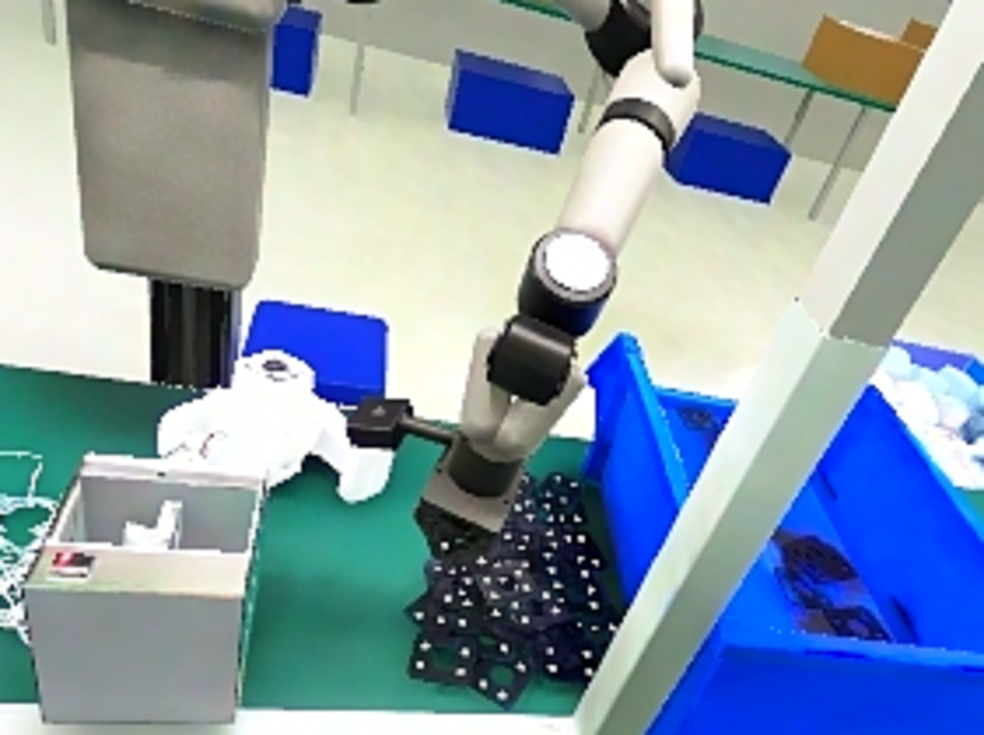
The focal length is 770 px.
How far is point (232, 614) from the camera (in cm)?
50.7
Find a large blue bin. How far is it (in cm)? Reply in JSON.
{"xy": [950, 621], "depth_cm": 73.2}
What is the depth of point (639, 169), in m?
0.586
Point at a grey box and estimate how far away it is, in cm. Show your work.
Pixel: (124, 638)
Edges: (128, 724), (153, 458)
Span in pixels = √((153 − 128)² + (724 − 458)²) = 267 px
Actual span ≈ 19.1 cm
Depth = focal length × actual span ÷ span in pixels = 770 × 19.1 ÷ 267 = 55.1 cm
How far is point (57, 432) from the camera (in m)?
0.769
